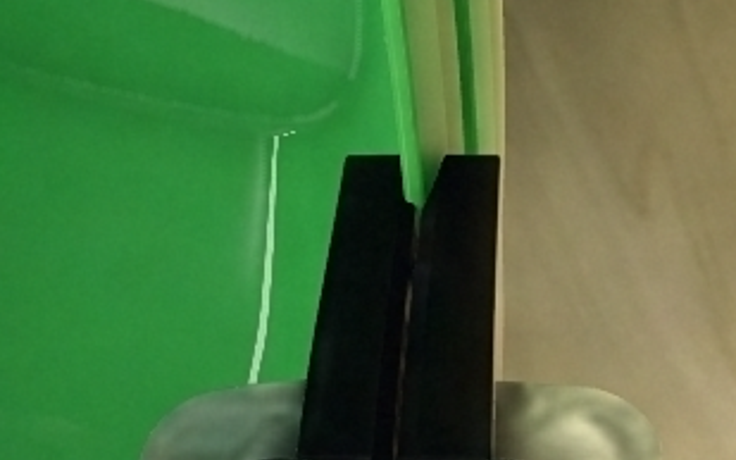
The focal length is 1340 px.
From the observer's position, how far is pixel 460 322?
0.104 meters

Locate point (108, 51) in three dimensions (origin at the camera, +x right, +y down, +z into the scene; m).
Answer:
(-0.045, -0.031, 0.240)

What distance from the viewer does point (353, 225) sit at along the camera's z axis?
11.3 centimetres

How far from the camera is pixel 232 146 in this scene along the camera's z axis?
0.771ft

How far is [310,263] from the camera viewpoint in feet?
0.728

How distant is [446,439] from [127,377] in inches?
5.61

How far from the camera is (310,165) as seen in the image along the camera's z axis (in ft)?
0.743

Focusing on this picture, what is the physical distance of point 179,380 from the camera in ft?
0.740

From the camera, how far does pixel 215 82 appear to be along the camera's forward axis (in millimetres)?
232

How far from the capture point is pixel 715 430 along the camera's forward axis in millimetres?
261

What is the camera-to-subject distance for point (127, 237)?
9.39 inches

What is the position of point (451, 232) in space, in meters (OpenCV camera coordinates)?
(0.007, 0.000, 0.112)

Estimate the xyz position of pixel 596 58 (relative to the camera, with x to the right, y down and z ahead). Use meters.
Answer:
(0.038, -0.029, 0.220)

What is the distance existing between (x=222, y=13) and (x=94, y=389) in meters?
0.066

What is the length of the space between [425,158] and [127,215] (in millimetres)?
134
